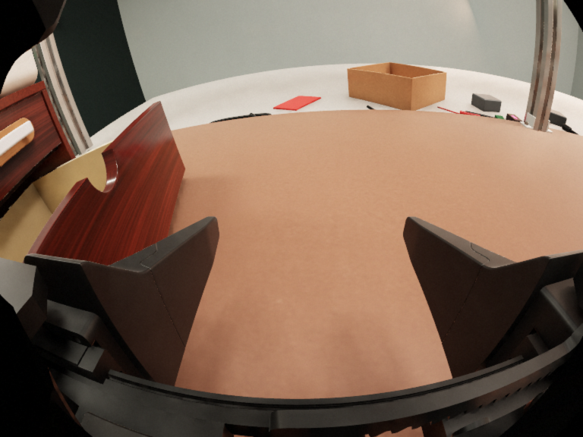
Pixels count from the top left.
How much more forward travel do the fingers need to be level with the spot at x=413, y=196?
0.117m
How far are the fingers' ends from the carton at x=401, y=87?
0.450m
Q: how far are the fingertips from the spot at x=389, y=120?
0.350m
Give the horizontal offset in the image from the fingertips to the spot at x=196, y=136.
0.192m left
